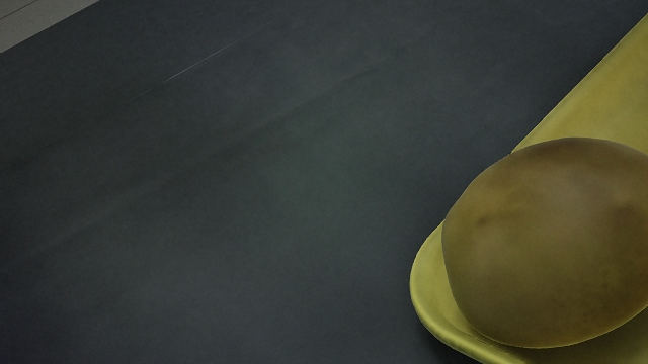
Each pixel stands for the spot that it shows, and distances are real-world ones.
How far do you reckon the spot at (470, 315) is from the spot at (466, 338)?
7 millimetres
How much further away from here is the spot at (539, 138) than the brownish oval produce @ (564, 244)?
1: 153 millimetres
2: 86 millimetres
2: 86 millimetres
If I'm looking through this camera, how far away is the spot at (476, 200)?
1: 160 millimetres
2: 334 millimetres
2: 334 millimetres
